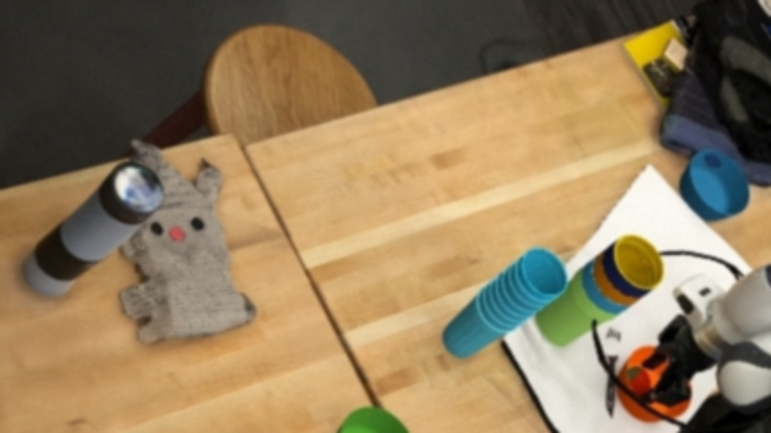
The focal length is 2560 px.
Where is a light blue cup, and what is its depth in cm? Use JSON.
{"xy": [550, 279], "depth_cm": 358.8}
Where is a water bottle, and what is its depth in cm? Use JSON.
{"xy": [47, 270], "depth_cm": 329.9}
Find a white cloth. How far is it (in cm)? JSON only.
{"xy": [549, 372], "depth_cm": 378.5}
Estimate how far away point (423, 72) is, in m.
5.346
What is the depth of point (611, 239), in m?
3.969
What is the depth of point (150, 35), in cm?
496.4
